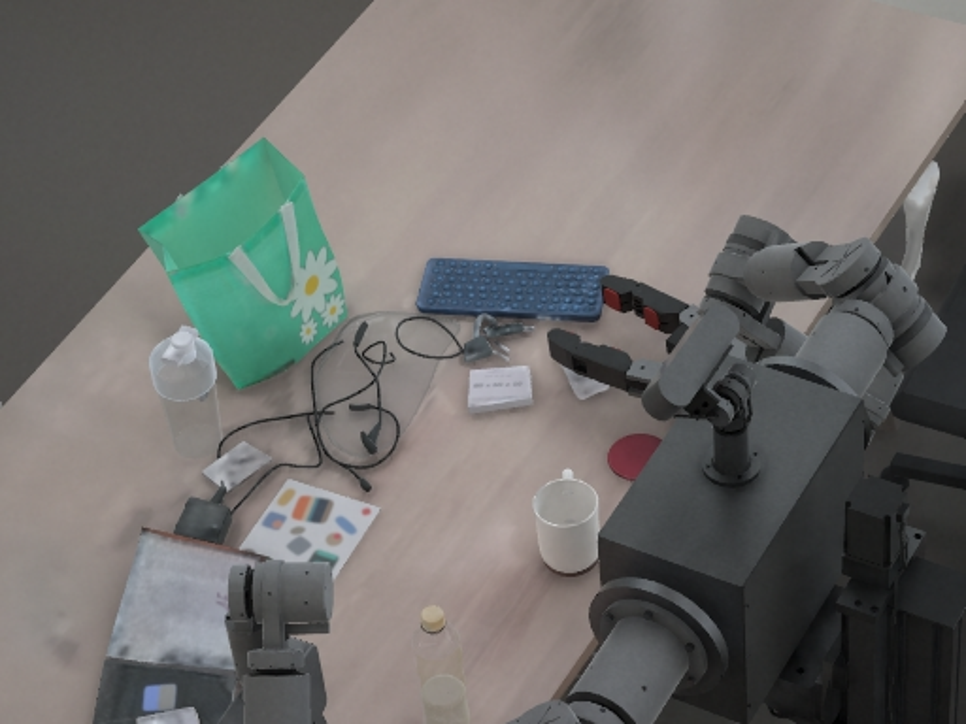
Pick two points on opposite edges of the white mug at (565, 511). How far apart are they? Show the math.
Actual span ~ 14.1 cm
Endpoints: (563, 471), (569, 576)
Span in the image = sqrt((569 - 563)**2 + (576 - 471)**2) = 105 px
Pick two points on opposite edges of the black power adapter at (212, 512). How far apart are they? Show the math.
Actual span ~ 6.8 cm
Endpoints: (185, 506), (231, 517)
Span in the image = sqrt((231 - 185)**2 + (517 - 506)**2) = 47 px
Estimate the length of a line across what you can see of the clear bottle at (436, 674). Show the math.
Actual span ~ 5.9 cm
Endpoints: (417, 677), (463, 671)
Span in the image = sqrt((463 - 417)**2 + (677 - 671)**2) = 46 px
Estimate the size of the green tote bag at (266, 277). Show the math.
Actual span ~ 28.8 cm
Endpoints: (204, 181), (311, 348)
Span in the image = sqrt((311 - 204)**2 + (348 - 181)**2) = 198 px
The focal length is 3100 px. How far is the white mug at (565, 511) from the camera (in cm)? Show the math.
Distance from the camera = focal length * actual span / span in the image = 3100 * 14.1 / 105 = 416.3 cm
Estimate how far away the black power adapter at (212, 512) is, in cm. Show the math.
Distance from the camera = focal length * actual span / span in the image = 3100 * 6.8 / 47 = 448.5 cm
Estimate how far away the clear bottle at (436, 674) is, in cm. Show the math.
Distance from the camera = focal length * actual span / span in the image = 3100 * 5.9 / 46 = 397.6 cm
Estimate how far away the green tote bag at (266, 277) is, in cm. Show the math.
Distance from the camera = focal length * actual span / span in the image = 3100 * 28.8 / 198 = 450.9 cm
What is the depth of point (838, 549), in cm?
364.3
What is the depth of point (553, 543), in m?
4.104
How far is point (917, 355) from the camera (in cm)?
377.8
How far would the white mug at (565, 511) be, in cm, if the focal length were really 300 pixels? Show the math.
Distance from the camera = focal length * actual span / span in the image = 300 * 14.1 / 105 = 40.3 cm
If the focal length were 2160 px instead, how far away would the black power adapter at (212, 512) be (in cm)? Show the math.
Distance from the camera = focal length * actual span / span in the image = 2160 * 6.8 / 47 = 312.5 cm
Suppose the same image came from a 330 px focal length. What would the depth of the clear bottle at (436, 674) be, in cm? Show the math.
Distance from the camera = focal length * actual span / span in the image = 330 * 5.9 / 46 = 42.3 cm
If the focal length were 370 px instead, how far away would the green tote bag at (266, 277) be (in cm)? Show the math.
Distance from the camera = focal length * actual span / span in the image = 370 * 28.8 / 198 = 53.8 cm
